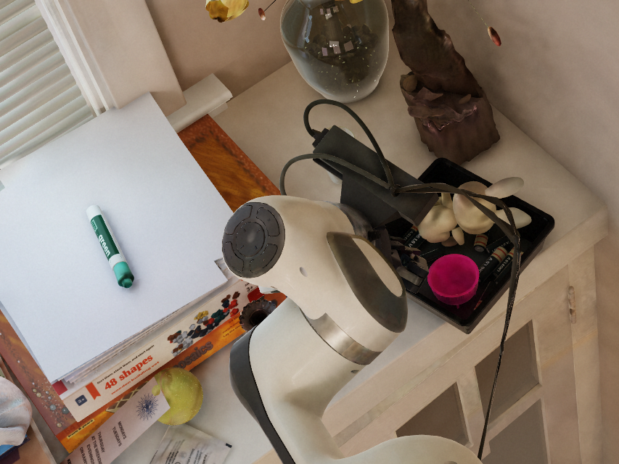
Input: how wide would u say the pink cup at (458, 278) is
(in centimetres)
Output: The breadth of the pink cup at (458, 278) is about 6 centimeters.
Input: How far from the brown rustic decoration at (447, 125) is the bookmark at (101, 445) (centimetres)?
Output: A straight line from the bookmark at (101, 445) to the brown rustic decoration at (447, 125) would be 54 centimeters long.
